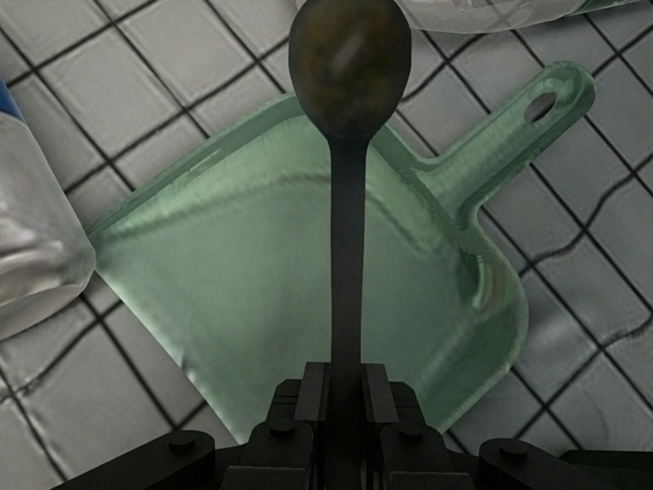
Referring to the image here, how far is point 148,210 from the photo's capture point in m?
0.22

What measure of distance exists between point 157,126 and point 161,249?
2.05 inches

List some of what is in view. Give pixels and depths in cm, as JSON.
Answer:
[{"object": "black spoon", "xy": [347, 39], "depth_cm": 16.1}]

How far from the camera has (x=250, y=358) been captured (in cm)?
22.0

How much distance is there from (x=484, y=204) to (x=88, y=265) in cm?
16.6

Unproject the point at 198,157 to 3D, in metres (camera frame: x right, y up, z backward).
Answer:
(-0.050, 0.034, -0.219)

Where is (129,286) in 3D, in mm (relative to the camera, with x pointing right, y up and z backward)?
(-76, -16, -216)

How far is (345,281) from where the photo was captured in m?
0.15

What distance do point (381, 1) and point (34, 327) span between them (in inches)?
6.58

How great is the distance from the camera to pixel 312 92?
6.20 inches

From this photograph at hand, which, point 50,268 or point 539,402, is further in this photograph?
point 539,402

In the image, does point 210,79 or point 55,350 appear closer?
point 55,350

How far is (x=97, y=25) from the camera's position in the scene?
0.23 m

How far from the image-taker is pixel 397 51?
0.16 metres

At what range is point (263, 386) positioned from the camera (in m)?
0.22

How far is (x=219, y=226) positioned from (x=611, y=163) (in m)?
0.19

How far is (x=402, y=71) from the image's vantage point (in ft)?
0.51

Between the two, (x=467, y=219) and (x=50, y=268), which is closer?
(x=50, y=268)
